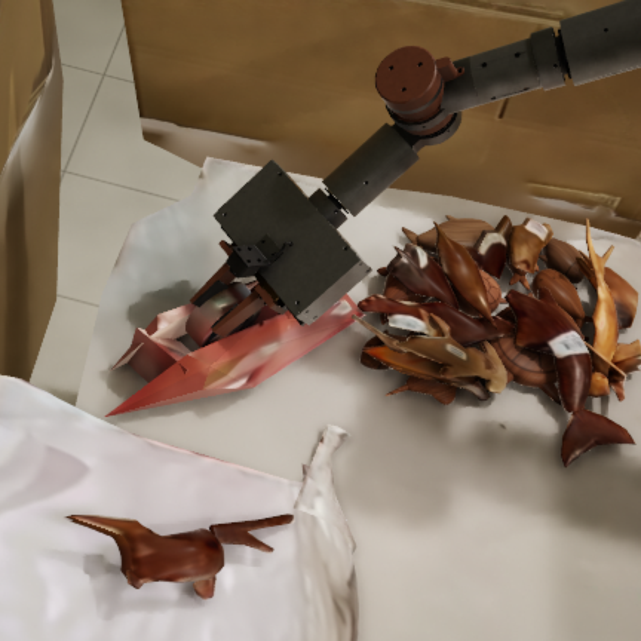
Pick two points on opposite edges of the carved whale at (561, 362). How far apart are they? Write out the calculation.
True span ≈ 17.4 cm
Endpoints: (535, 298), (596, 446)
Span in pixels = √((596 − 535)² + (446 − 298)²) = 160 px
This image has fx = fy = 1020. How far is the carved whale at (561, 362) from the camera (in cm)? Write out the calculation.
Distance = focal length × true span ÷ span in pixels = 1020 × 17.4 ÷ 160 = 110.9 cm
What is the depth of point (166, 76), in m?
1.286
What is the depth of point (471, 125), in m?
1.253
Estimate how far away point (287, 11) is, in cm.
113.9
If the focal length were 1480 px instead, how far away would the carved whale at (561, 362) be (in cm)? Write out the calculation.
Distance = focal length × true span ÷ span in pixels = 1480 × 17.4 ÷ 160 = 160.9 cm
